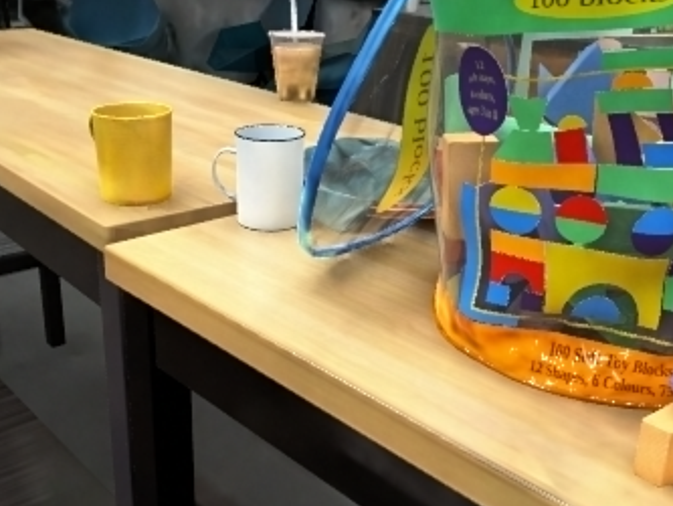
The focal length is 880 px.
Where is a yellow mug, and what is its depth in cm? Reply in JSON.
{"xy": [138, 136], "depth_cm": 95.3}
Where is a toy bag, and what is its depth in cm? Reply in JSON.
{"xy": [659, 235], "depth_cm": 54.8}
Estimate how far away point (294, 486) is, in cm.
217.6
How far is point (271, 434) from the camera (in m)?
0.743
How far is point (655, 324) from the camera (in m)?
0.581
